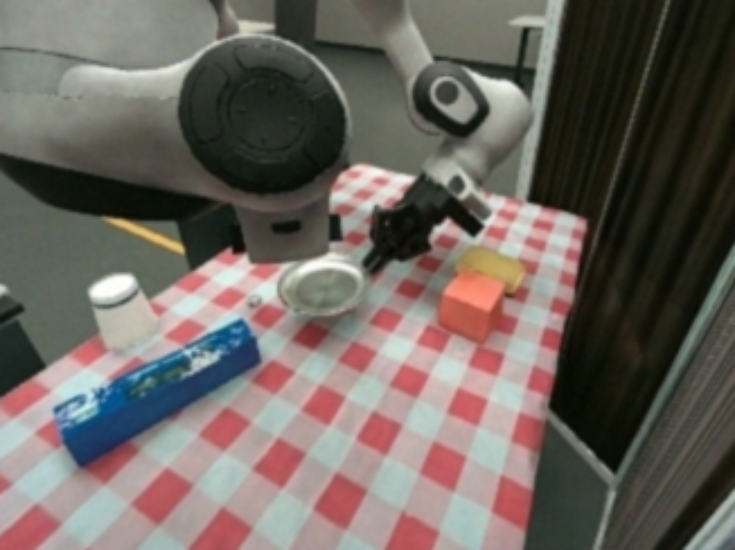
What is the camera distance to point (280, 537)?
17.89 inches

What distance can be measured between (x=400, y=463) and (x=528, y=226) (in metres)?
0.56

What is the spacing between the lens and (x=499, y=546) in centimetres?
43.3

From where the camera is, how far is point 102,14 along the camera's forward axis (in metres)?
0.19

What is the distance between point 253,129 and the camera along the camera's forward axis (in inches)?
7.13

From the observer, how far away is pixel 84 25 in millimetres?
190

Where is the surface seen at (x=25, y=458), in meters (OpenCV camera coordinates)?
(-0.357, 0.188, 0.533)

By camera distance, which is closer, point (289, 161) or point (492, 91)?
point (289, 161)

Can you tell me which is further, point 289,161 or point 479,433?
point 479,433

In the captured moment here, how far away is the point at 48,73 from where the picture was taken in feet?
0.63

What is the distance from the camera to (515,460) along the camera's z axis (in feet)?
1.61

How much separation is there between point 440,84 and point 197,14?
380 mm

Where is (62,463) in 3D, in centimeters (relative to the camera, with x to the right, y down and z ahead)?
(-31.7, 19.2, 52.7)

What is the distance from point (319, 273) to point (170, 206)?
45.5 centimetres

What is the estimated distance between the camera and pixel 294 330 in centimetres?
65.7

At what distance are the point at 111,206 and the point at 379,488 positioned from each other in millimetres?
390

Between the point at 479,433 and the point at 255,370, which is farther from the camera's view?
the point at 255,370
